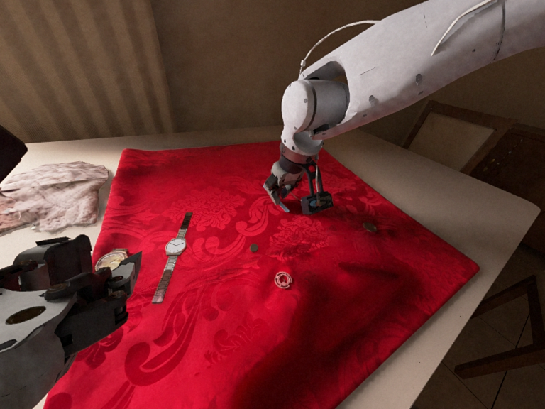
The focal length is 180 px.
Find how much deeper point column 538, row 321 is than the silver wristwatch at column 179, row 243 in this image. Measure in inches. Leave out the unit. 14.0
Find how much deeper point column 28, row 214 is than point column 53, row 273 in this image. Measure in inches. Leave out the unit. 8.4
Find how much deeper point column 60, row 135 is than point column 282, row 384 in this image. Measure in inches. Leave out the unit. 19.8
